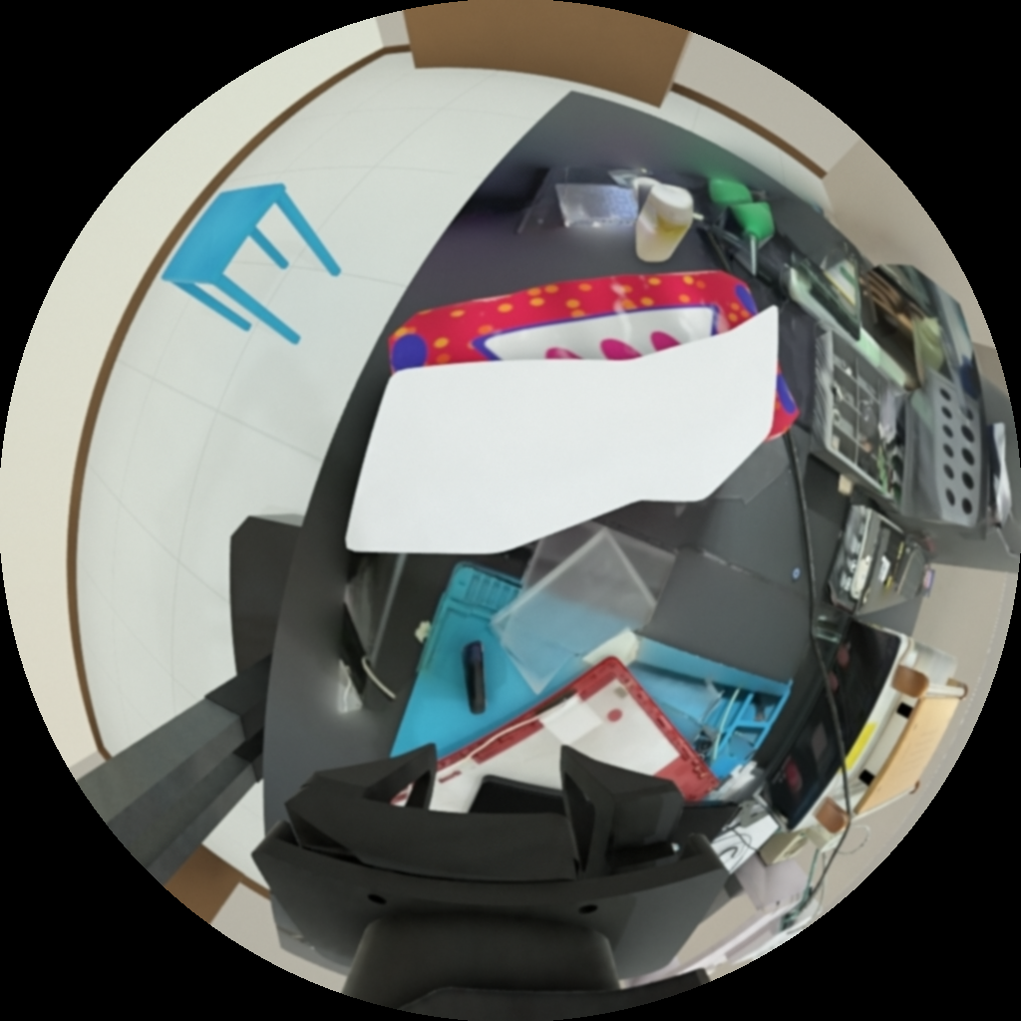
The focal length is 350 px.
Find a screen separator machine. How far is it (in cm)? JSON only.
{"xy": [865, 661], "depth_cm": 16.6}
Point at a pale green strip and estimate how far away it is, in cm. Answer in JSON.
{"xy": [881, 366], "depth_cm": 19.4}
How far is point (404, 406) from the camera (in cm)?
10.9
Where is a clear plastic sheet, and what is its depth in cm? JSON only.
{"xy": [563, 594], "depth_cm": 20.6}
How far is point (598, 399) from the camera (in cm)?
10.8
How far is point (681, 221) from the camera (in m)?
0.164
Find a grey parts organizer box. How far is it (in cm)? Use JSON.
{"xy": [850, 449], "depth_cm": 18.4}
